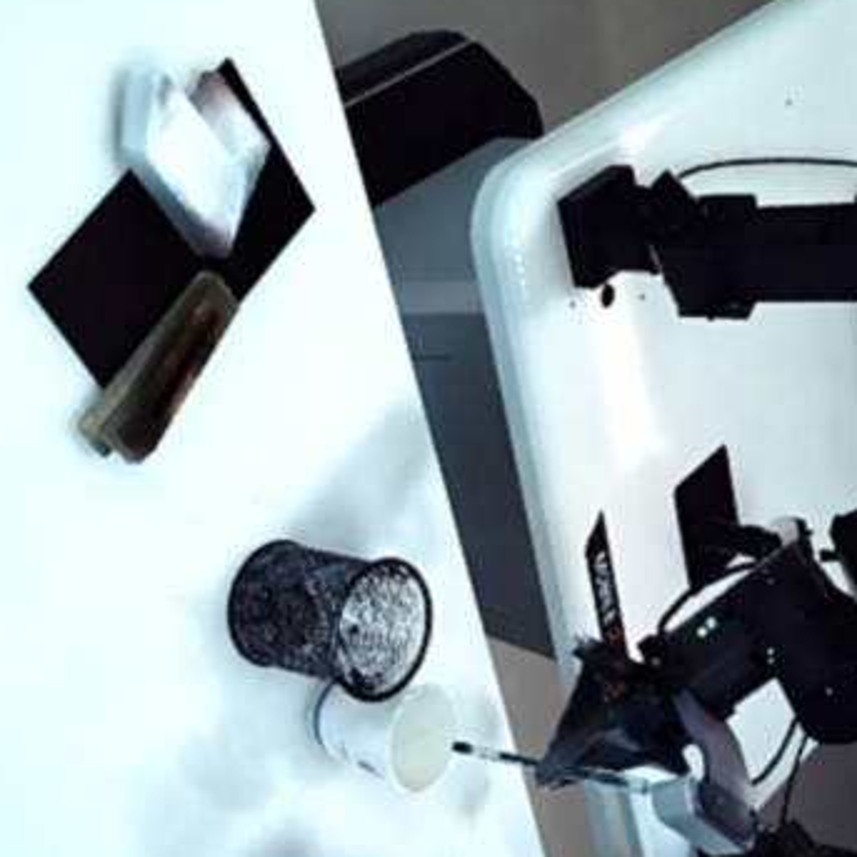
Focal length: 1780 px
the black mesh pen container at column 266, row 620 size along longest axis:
0.129 meters
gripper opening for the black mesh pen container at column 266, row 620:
0.077 meters
